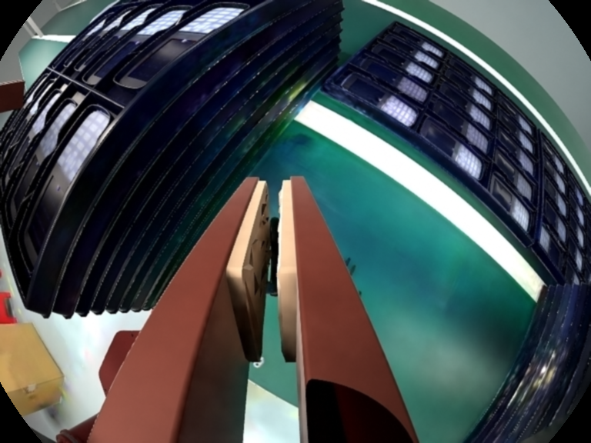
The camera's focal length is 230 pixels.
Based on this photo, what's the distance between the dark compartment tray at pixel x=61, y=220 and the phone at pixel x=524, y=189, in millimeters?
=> It's about 578 mm.
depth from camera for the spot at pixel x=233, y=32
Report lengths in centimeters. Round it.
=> The spot at pixel x=233, y=32 sits about 12 cm away.
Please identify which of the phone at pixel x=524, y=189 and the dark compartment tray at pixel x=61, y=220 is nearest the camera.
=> The closer one is the dark compartment tray.
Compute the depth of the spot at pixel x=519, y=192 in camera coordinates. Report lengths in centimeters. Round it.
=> Maybe 27 cm.
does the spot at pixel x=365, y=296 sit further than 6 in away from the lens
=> yes
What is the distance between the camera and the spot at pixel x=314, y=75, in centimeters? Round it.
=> The camera is 26 cm from the spot at pixel x=314, y=75.
